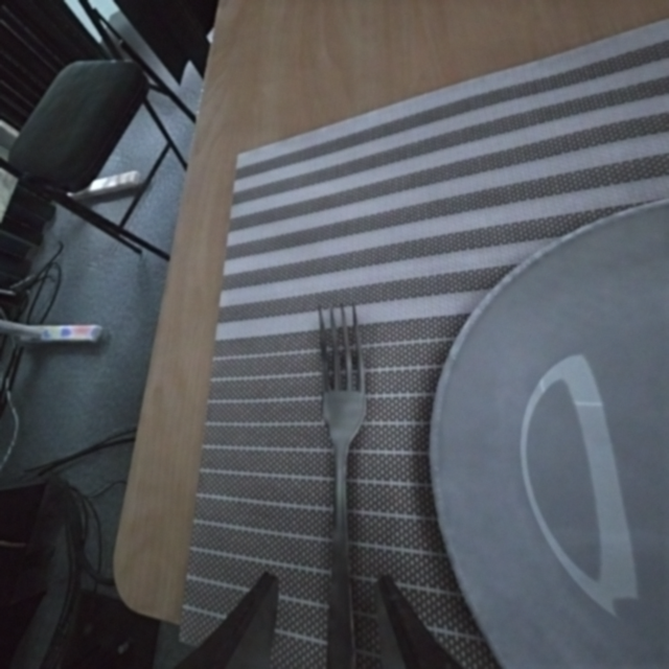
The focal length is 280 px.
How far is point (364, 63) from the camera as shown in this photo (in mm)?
206

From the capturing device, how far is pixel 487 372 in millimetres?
116

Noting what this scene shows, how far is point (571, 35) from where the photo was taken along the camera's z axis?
160 millimetres

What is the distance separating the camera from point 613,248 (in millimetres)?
112

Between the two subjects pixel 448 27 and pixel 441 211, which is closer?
pixel 441 211

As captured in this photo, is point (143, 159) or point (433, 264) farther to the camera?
point (143, 159)

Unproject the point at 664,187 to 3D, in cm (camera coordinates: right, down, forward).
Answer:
(14.5, -6.5, 12.4)

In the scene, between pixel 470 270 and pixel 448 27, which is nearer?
pixel 470 270

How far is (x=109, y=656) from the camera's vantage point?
72.8cm

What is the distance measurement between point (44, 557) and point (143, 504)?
48.21 inches

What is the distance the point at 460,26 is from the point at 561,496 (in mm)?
277

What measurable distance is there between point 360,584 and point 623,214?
0.603 feet

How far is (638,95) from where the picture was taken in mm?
137

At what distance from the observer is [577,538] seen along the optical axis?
0.099 m

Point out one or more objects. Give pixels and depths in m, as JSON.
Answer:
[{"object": "silver fork", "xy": [345, 424], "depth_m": 0.135}]

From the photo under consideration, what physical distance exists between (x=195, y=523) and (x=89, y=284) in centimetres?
151.9

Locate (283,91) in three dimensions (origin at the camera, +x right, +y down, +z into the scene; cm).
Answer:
(-4.1, -19.6, 22.7)

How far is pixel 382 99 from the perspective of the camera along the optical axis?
192 mm
